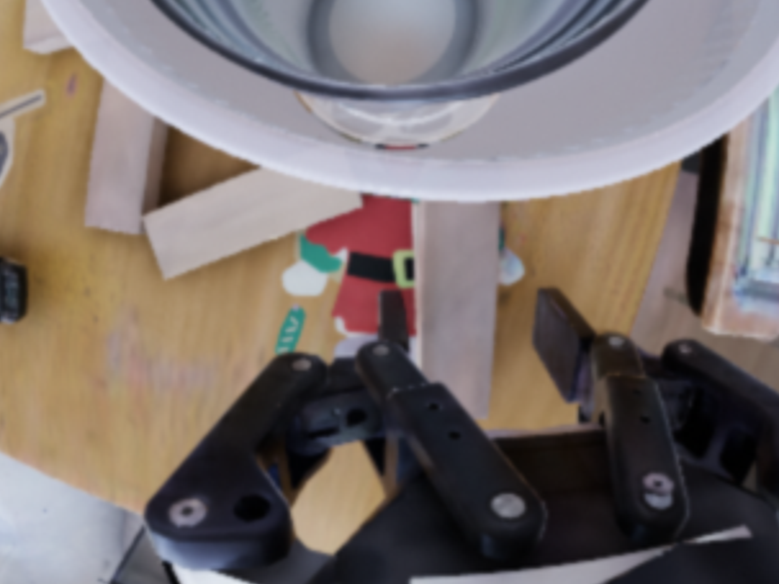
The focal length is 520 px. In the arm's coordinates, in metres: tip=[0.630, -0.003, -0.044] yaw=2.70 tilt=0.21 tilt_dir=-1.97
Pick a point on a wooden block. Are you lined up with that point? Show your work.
Wooden block: at (258, 209)
Spot straight below the gripper: (463, 305)
Gap right in the picture ≈ -0.071 m
Gap up in the picture ≈ 0.033 m
Picture right, in the arm's axes = (cos(yaw), sin(yaw)) = (cos(2.70), sin(2.70)) = (-0.904, 0.427)
Picture up, in the arm's axes = (-sin(yaw), cos(yaw)) = (-0.427, -0.904)
Move = gap right · picture right + gap up · picture up = -0.071 · (-0.904, 0.427) + 0.033 · (-0.427, -0.904) = (0.050, -0.060) m
New position = tip + move = (0.630, -0.003) + (0.050, -0.060) = (0.680, -0.063) m
Distance to move = √(0.050² + (-0.060)²) = 0.078 m
Lined up (within 0.02 m)? 0.078 ≥ 0.02, so no
